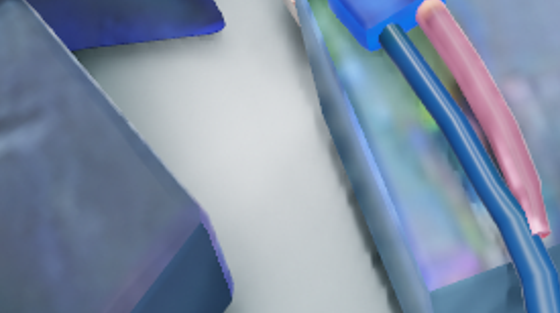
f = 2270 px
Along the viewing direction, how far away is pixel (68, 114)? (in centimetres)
47.2

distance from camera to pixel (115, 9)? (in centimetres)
52.4

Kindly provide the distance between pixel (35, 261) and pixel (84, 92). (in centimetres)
4.0

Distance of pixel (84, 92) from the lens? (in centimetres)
47.5

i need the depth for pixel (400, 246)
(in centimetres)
42.8

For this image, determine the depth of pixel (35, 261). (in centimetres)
45.6

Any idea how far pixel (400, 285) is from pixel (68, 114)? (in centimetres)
7.8

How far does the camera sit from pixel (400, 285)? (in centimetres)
46.3

